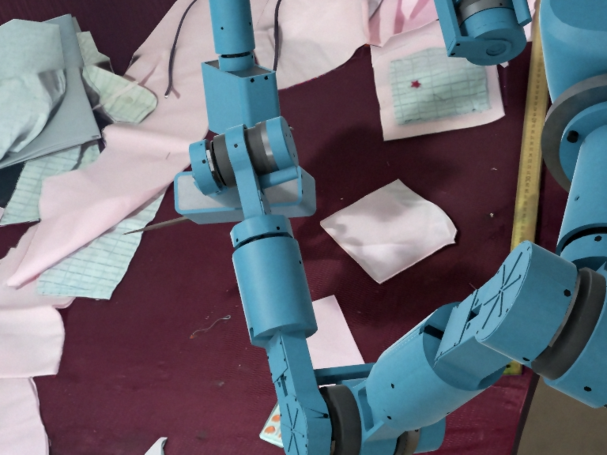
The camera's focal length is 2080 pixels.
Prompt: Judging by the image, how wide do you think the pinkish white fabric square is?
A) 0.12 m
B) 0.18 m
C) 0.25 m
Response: A

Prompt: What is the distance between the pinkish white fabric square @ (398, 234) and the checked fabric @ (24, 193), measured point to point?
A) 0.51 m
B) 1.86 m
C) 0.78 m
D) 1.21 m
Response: A

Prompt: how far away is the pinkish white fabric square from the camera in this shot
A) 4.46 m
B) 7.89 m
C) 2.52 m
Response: C

